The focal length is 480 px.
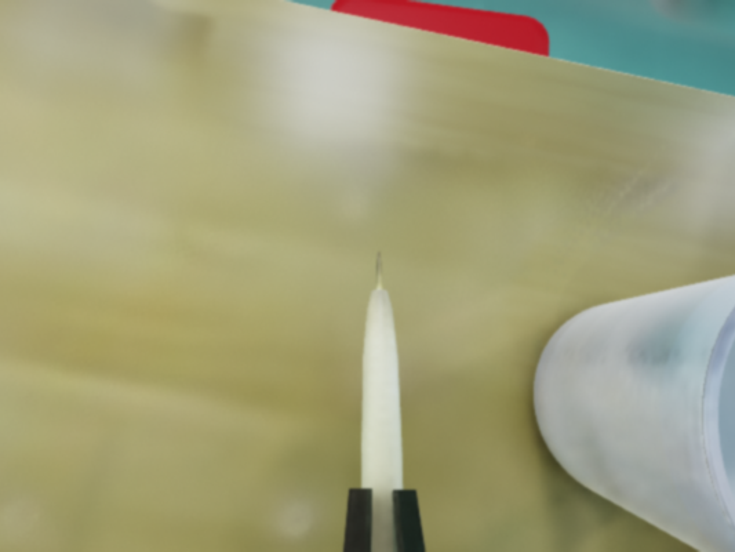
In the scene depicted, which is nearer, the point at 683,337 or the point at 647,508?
the point at 683,337

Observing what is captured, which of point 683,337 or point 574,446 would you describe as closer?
point 683,337

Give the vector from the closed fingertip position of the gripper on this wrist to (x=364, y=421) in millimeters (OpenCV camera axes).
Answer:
(-5, -25, 8)

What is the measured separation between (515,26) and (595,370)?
541 millimetres

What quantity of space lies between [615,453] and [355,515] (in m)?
0.119

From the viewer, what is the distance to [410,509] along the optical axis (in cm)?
12.6

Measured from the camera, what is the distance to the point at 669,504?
0.163 metres

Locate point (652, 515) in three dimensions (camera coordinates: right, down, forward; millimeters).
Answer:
(109, 91, 183)

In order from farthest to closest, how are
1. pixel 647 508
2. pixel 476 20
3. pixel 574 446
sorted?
pixel 476 20, pixel 574 446, pixel 647 508

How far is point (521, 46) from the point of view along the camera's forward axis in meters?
0.602

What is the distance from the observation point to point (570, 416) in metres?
0.222

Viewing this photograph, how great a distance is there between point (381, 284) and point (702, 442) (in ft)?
0.347

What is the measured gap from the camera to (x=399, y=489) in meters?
0.138

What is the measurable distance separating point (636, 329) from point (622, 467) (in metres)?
0.054

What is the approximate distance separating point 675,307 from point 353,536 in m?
0.144

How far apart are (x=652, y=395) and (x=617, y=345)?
0.118 feet

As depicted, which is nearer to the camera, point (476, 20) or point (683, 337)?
point (683, 337)

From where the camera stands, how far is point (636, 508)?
0.196 meters

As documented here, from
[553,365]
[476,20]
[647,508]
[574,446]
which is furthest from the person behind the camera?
[476,20]

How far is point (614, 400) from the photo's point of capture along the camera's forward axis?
18.6 cm

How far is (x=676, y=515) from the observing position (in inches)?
6.42

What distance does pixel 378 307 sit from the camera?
156 mm

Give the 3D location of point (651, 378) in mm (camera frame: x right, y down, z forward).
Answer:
(99, 36, 167)

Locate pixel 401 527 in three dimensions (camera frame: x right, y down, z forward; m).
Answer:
(0.009, 0.062, 0.119)

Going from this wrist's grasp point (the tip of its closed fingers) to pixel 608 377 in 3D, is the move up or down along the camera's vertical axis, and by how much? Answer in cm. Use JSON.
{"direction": "up", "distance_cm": 2.9}

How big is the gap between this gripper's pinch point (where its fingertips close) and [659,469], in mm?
97
